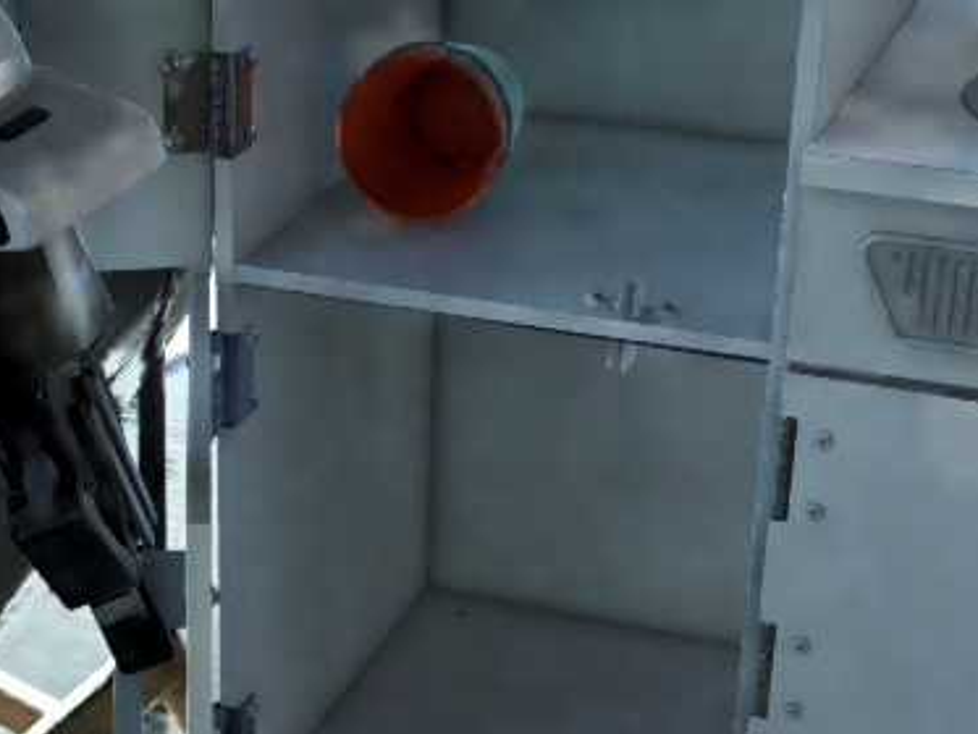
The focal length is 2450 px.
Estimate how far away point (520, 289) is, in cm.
104.8
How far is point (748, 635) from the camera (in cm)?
105.2
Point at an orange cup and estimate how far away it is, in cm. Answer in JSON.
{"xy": [436, 124], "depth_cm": 118.8}
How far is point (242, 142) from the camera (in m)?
1.056
